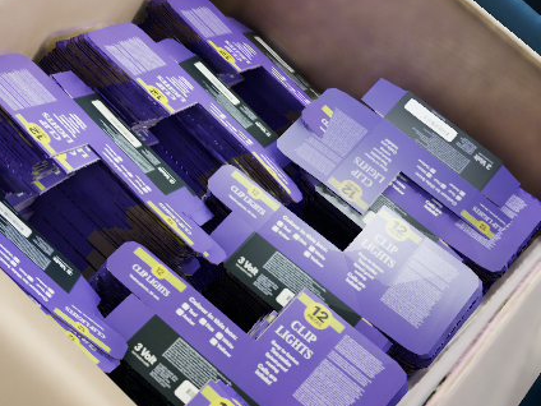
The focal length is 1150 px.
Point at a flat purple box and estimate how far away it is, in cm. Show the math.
Position in the image: (375, 152)
Opposite edges: (333, 113), (494, 235)
Apparent size = √((494 − 333)² + (235 − 113)²) = 202 px
Real size ≈ 17.0 cm
Distance from the camera = focal length × real size ÷ apparent size = 1150 × 17.0 ÷ 202 = 96.8 cm
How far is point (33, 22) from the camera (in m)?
0.887
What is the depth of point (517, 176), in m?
1.026
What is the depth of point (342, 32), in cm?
107.0
